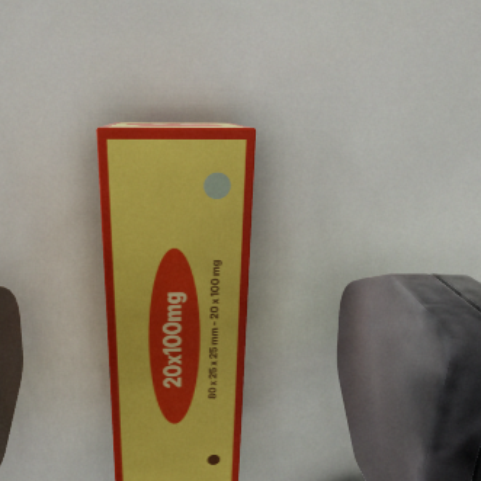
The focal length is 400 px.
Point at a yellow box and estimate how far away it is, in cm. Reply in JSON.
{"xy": [150, 204], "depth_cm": 7.0}
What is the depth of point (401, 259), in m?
0.105
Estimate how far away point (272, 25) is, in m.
0.087
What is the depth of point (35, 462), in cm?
11.5
